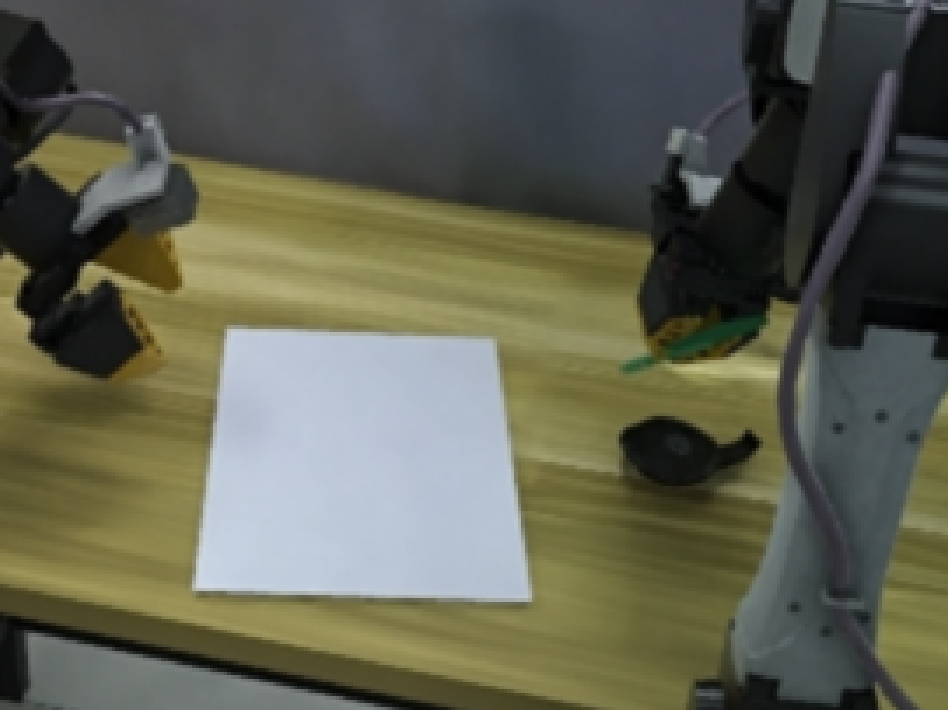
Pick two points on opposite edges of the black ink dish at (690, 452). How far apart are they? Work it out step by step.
True size: about 8.5 cm
Edges: (619, 443), (736, 465)
Apparent size = sqrt((736 - 619)^2 + (465 - 443)^2) = 119 px
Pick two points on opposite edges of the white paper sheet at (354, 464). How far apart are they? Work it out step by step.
True size: about 21.3 cm
Edges: (210, 460), (513, 470)
Apparent size = sqrt((513 - 210)^2 + (470 - 460)^2) = 303 px
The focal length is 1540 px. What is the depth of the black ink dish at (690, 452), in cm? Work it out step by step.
Depth = focal length * true size / apparent size = 1540 * 8.5 / 119 = 110.0 cm
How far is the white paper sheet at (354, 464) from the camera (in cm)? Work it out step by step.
Depth = focal length * true size / apparent size = 1540 * 21.3 / 303 = 108.3 cm
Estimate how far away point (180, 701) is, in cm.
187.1
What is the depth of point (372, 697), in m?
1.727
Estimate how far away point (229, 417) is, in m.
1.117
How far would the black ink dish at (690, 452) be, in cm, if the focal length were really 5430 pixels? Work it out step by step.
Depth = focal length * true size / apparent size = 5430 * 8.5 / 119 = 387.9 cm
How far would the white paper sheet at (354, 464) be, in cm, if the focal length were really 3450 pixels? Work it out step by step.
Depth = focal length * true size / apparent size = 3450 * 21.3 / 303 = 242.5 cm
